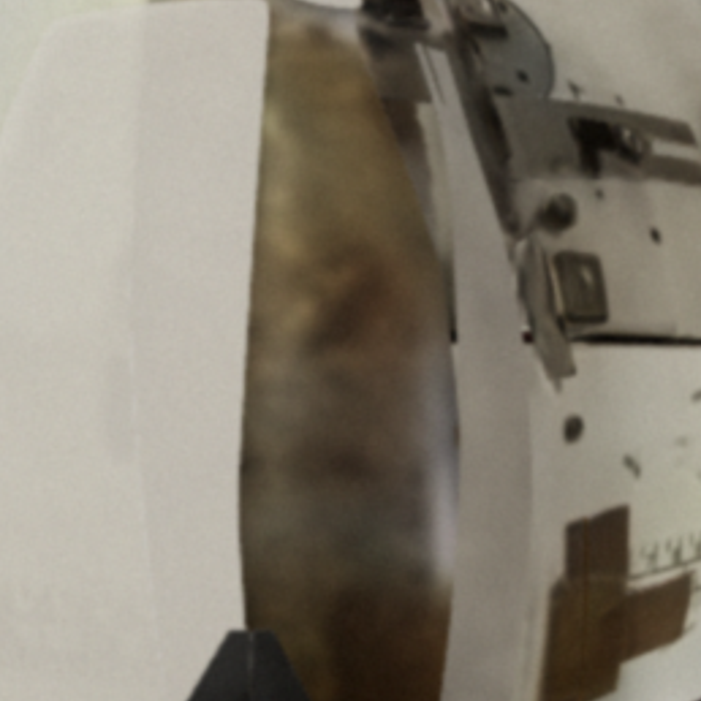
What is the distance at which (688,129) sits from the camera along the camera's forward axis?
14.0 centimetres

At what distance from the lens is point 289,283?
0.345 feet

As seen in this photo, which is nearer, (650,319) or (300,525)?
(300,525)

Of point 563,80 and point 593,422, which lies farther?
point 563,80

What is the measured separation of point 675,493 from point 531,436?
5.1cm

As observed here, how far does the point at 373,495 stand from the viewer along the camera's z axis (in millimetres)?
101

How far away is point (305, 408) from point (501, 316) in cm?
4.8

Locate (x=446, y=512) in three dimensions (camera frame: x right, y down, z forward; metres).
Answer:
(0.021, 0.034, 0.103)

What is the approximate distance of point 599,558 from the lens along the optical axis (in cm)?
10.7

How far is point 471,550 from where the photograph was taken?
0.100 m

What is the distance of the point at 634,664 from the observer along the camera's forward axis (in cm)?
10.6

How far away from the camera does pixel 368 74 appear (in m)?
0.118

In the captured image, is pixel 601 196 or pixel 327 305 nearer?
pixel 327 305

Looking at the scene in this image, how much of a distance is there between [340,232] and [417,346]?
0.030m

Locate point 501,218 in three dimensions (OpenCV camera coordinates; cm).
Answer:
(3.8, -3.3, 12.0)

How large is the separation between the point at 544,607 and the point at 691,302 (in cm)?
9.5

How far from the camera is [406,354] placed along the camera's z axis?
0.107 meters
